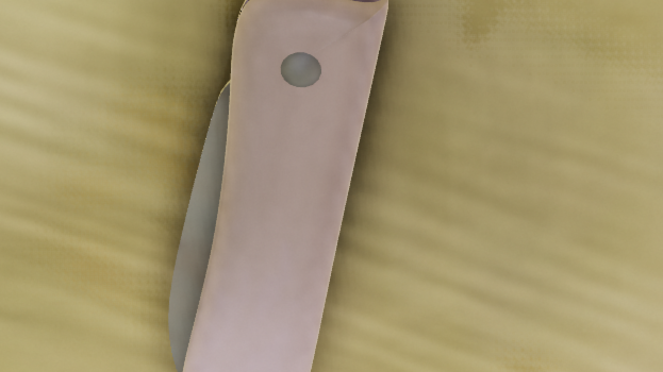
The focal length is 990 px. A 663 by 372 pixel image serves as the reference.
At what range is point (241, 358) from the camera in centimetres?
16.3

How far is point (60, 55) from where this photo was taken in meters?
0.142

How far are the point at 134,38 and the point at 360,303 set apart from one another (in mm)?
59

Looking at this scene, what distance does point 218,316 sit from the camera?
15.8cm

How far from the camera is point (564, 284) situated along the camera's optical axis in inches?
6.44

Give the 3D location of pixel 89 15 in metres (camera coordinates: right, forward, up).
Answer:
(-0.034, 0.138, 0.024)

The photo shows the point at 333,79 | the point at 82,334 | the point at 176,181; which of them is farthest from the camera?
the point at 82,334

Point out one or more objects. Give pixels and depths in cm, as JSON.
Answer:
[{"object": "pink folding knife", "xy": [219, 343], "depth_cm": 16.1}]

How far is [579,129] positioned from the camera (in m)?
0.146

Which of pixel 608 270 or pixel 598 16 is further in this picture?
pixel 608 270

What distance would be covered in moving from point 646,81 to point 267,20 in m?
0.055

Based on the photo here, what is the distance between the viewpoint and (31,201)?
0.158 metres

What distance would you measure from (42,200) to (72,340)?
0.102ft

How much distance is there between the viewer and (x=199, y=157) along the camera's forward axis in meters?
0.152

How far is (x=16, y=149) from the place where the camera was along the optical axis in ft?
0.500

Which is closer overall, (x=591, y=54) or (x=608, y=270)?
(x=591, y=54)

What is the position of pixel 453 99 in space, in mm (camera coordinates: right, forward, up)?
(18, 144, 13)

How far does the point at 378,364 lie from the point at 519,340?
0.025m
